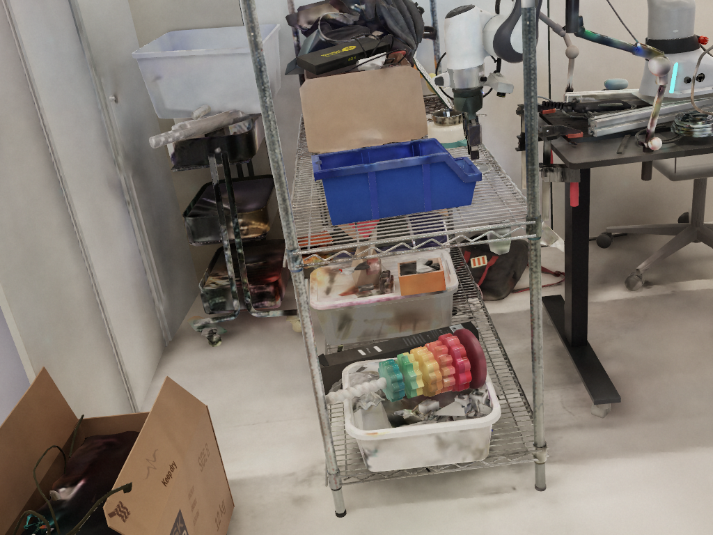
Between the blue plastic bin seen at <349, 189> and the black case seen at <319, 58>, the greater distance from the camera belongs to the black case.
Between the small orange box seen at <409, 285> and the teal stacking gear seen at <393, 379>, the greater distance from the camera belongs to the small orange box.
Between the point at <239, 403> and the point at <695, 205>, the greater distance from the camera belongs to the point at <695, 205>.
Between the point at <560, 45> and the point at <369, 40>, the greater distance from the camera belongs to the point at <560, 45>.
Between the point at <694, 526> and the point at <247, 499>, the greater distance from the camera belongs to the point at <247, 499>.
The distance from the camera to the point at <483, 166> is 1.83 m.
